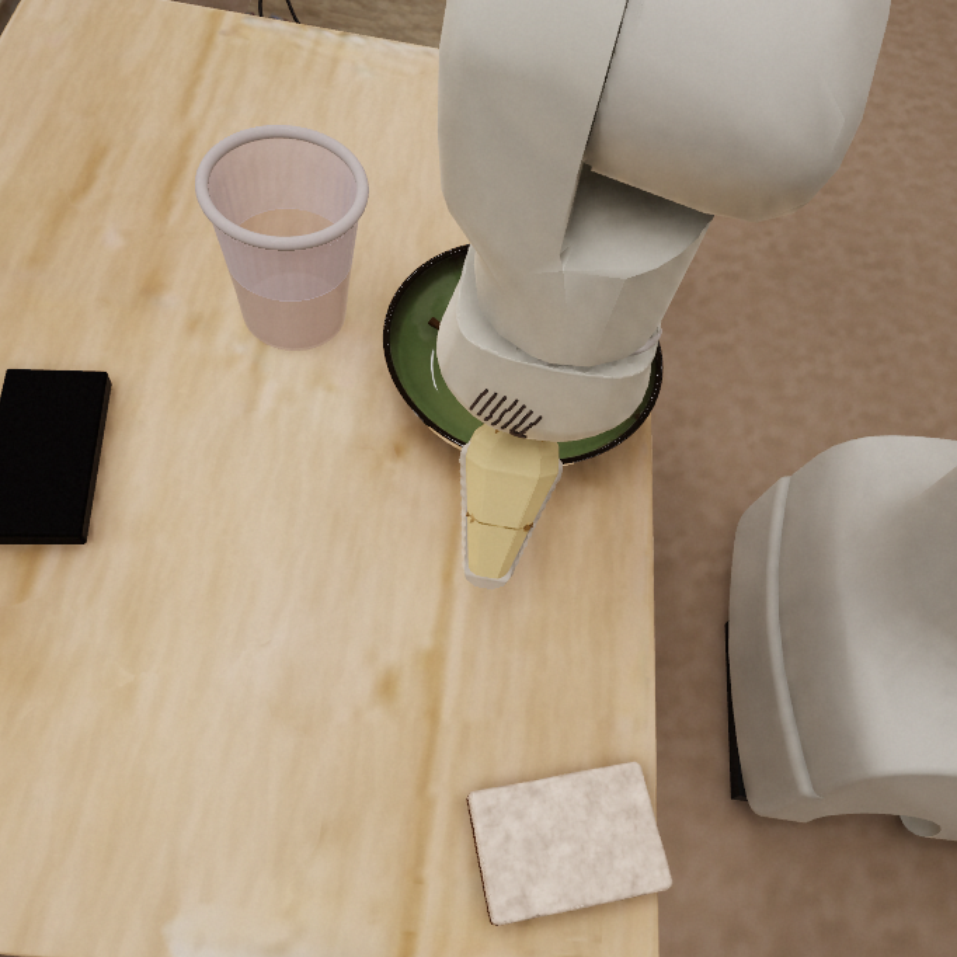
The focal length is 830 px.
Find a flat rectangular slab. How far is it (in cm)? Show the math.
Pixel: (598, 849)
Opposite edges: (478, 860), (656, 823)
Size in the image = √((656 - 478)² + (860 - 823)²) = 182 px
Actual size ≈ 10.5 cm
Distance from the camera = focal length · actual size / size in the image = 830 · 10.5 / 182 = 47.9 cm
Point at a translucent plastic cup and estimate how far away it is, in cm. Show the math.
Pixel: (291, 263)
Opposite edges: (224, 259), (367, 204)
Size in the image = √((367 - 224)² + (259 - 204)²) = 153 px
Actual size ≈ 10.0 cm
Distance from the camera = focal length · actual size / size in the image = 830 · 10.0 / 153 = 54.2 cm
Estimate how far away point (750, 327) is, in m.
1.27
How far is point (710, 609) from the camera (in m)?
1.05
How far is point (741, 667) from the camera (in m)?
0.95
